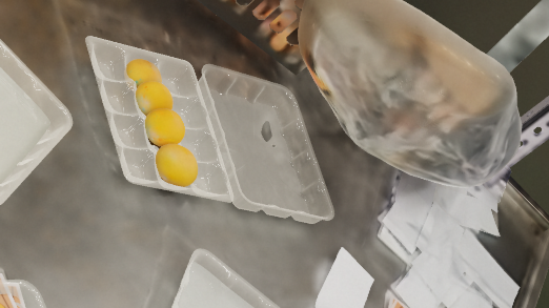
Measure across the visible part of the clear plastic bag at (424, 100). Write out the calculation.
Physical span ≈ 35.2 cm
Opposite edges: (299, 19), (512, 158)
Span in pixels = √((512 - 299)² + (158 - 19)²) = 254 px
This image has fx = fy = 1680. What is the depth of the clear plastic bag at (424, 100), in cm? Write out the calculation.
Depth = focal length · physical span / span in pixels = 1680 · 35.2 / 254 = 232.8 cm
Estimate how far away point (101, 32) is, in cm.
205.5
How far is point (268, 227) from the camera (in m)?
2.09
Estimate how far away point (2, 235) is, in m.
1.77
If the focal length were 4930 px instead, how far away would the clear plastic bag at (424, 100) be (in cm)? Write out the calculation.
Depth = focal length · physical span / span in pixels = 4930 · 35.2 / 254 = 683.2 cm
